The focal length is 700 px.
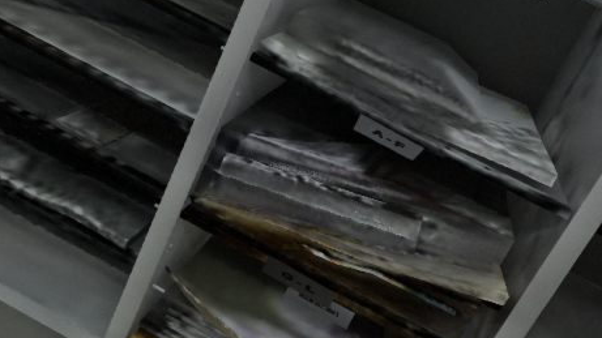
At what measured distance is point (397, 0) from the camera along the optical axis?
28.15 inches

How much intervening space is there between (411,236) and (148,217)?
232mm

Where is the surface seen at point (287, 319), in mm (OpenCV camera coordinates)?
(-11, 125, 587)

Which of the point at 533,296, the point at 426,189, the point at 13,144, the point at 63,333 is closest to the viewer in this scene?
the point at 533,296

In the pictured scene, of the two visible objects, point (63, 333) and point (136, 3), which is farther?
point (136, 3)

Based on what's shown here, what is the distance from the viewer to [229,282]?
599 millimetres

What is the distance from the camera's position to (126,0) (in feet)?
2.273

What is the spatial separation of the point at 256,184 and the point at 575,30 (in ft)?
1.284

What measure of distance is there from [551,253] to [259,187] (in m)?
0.200

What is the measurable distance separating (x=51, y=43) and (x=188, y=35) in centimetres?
19.5

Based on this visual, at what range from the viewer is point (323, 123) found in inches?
22.23

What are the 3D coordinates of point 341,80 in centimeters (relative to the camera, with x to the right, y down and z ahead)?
(2.7, -5.9, 45.9)

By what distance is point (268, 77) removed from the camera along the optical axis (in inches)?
22.20

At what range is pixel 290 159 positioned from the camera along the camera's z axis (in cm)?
48.5

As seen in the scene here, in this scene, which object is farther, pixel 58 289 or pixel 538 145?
pixel 58 289

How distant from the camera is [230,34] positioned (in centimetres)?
45.3

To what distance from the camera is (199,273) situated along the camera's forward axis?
23.29 inches

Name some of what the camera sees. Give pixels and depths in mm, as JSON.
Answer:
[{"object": "mail", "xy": [447, 283], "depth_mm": 451}]
